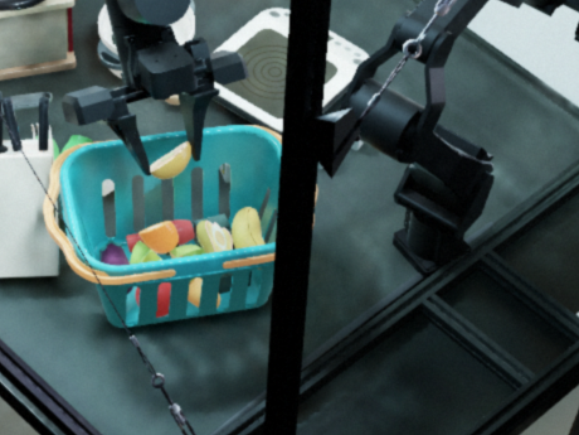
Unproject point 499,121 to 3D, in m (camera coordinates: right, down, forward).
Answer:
(0.249, -0.114, 2.289)

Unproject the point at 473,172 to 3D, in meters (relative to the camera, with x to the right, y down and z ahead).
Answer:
(0.194, -0.048, 2.024)

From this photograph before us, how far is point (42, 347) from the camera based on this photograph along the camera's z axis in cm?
203.3

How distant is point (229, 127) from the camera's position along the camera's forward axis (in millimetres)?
2069

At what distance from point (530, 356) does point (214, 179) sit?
1.284 ft

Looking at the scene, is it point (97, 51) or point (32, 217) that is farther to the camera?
point (97, 51)

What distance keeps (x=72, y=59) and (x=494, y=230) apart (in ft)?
1.792

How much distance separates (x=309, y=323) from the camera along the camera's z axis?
2.073 m

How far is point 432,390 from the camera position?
6.647 feet

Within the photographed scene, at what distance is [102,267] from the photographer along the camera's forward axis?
193.4 centimetres

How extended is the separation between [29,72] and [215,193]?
31.7 cm

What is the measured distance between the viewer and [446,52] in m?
1.797

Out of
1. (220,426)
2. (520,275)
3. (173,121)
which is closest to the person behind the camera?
(220,426)

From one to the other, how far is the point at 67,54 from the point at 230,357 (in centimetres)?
47.7

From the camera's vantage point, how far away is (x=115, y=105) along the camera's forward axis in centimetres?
195.1

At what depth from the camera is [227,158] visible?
2092mm

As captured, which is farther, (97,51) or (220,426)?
(97,51)
